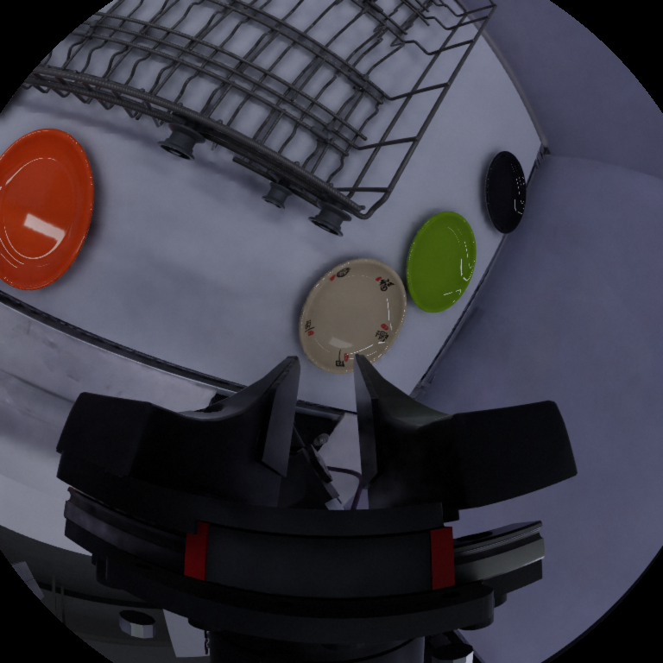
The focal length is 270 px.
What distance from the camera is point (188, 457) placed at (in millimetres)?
42

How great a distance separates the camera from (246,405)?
0.254ft

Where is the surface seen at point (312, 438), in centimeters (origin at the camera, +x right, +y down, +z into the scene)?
(-2.9, 16.7, 40.1)

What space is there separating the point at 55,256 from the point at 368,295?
0.358m

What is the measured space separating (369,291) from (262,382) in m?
0.258

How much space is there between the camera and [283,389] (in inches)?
4.25

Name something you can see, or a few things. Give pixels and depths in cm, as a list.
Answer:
- beige plate (367,300): 34.4 cm
- grey wire dish rack (181,141): 12.1 cm
- green plate (432,255): 36.2 cm
- black plate (499,183): 36.7 cm

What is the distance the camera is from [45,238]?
0.144 metres

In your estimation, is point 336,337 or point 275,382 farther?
point 336,337

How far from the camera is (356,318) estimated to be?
34.8cm

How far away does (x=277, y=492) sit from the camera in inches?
4.18

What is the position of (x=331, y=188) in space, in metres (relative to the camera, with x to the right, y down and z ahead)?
(0.000, -0.098, 0.171)

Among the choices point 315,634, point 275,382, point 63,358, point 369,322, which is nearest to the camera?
point 315,634

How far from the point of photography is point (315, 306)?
12.28 inches

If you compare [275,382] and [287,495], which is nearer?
[275,382]

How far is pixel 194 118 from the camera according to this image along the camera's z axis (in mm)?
112

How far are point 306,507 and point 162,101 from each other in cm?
33.6

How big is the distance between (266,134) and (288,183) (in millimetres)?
66
